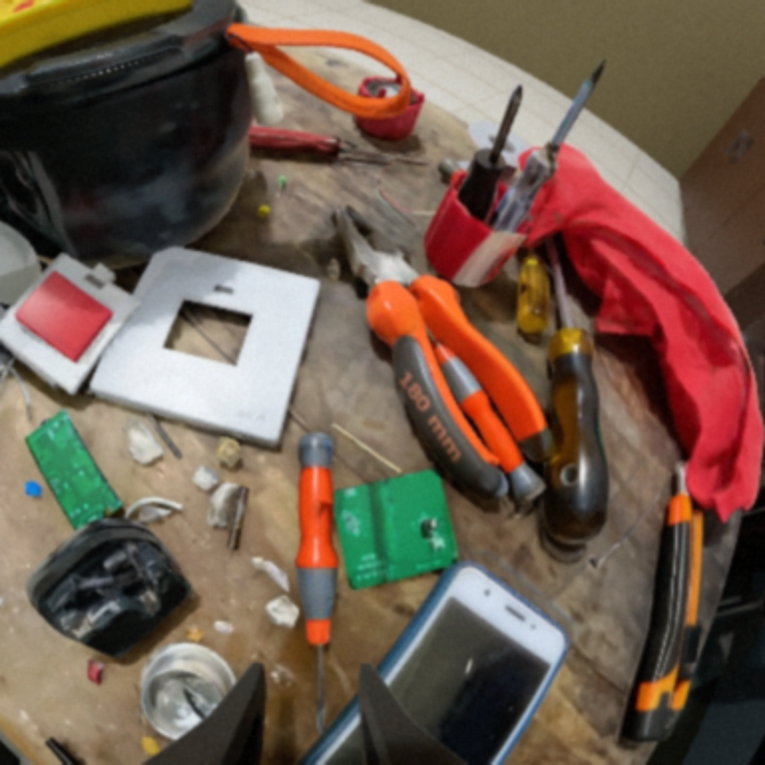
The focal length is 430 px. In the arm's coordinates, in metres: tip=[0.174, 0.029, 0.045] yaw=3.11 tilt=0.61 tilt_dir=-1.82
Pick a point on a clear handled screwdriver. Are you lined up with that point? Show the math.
Clear handled screwdriver: pixel (540, 162)
Going straight down, the gripper lands at: (295, 646)
Gap right in the picture ~ 0.102 m
Gap up in the picture ~ 0.198 m
Picture right, in the arm's axes = (cos(yaw), sin(yaw)) = (cos(3.11), sin(3.11)) = (-1.000, 0.032)
Picture up, in the arm's axes = (-sin(yaw), cos(yaw)) = (-0.032, -1.000)
Move = gap right * picture right + gap up * picture up = 0.102 * (-1.000, 0.032) + 0.198 * (-0.032, -1.000) = (-0.108, -0.195) m
Target = tip + move = (0.174, 0.029) + (-0.108, -0.195) = (0.066, -0.166) m
Distance to move = sqrt((-0.108)**2 + (-0.195)**2) = 0.223 m
Lined up (within 0.02 m)? 0.223 >= 0.02, so no
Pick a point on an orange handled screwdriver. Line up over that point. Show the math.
Orange handled screwdriver: pixel (315, 463)
Going straight down, the gripper lands at: (295, 646)
Gap right in the picture ~ 0.007 m
Gap up in the picture ~ 0.075 m
Picture right, in the arm's axes = (cos(yaw), sin(yaw)) = (cos(3.11), sin(3.11)) = (-1.000, 0.032)
Picture up, in the arm's axes = (-sin(yaw), cos(yaw)) = (-0.032, -1.000)
Move = gap right * picture right + gap up * picture up = 0.007 * (-1.000, 0.032) + 0.075 * (-0.032, -1.000) = (-0.009, -0.075) m
Target = tip + move = (0.174, 0.029) + (-0.009, -0.075) = (0.165, -0.046) m
Distance to move = sqrt((-0.009)**2 + (-0.075)**2) = 0.076 m
Already lined up (within 0.02 m)? 0.076 >= 0.02, so no
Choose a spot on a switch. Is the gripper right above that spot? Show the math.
Switch: pixel (50, 339)
Going straight down, the gripper lands at: (295, 646)
Gap right in the picture ~ -0.115 m
Gap up in the picture ~ 0.120 m
Picture right, in the arm's axes = (cos(yaw), sin(yaw)) = (cos(3.11), sin(3.11)) = (-1.000, 0.032)
Picture up, in the arm's axes = (-sin(yaw), cos(yaw)) = (-0.032, -1.000)
Move = gap right * picture right + gap up * picture up = -0.115 * (-1.000, 0.032) + 0.120 * (-0.032, -1.000) = (0.111, -0.124) m
Target = tip + move = (0.174, 0.029) + (0.111, -0.124) = (0.285, -0.095) m
Distance to move = sqrt(0.111**2 + (-0.124)**2) = 0.166 m
Lined up (within 0.02 m)? 0.166 >= 0.02, so no
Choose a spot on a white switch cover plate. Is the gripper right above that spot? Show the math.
White switch cover plate: pixel (158, 379)
Going straight down, the gripper lands at: (295, 646)
Gap right in the picture ~ -0.063 m
Gap up in the picture ~ 0.110 m
Picture right, in the arm's axes = (cos(yaw), sin(yaw)) = (cos(3.11), sin(3.11)) = (-1.000, 0.032)
Picture up, in the arm's axes = (-sin(yaw), cos(yaw)) = (-0.032, -1.000)
Move = gap right * picture right + gap up * picture up = -0.063 * (-1.000, 0.032) + 0.110 * (-0.032, -1.000) = (0.059, -0.112) m
Target = tip + move = (0.174, 0.029) + (0.059, -0.112) = (0.233, -0.083) m
Distance to move = sqrt(0.059**2 + (-0.112)**2) = 0.127 m
Lined up (within 0.02 m)? 0.127 >= 0.02, so no
